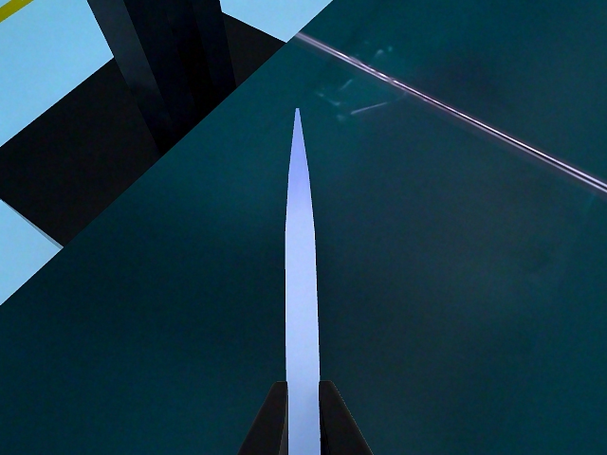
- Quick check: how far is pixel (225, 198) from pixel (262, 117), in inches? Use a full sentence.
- The straight-line distance between pixel (225, 198) and pixel (262, 117) is 2.0 inches.
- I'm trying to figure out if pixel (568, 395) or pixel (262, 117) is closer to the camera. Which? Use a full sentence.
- In the comparison between pixel (568, 395) and pixel (262, 117), the closer to the camera is pixel (568, 395).
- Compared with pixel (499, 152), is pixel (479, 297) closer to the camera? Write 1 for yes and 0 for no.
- 1
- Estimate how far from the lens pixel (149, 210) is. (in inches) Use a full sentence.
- The range from the camera to pixel (149, 210) is 7.7 inches.
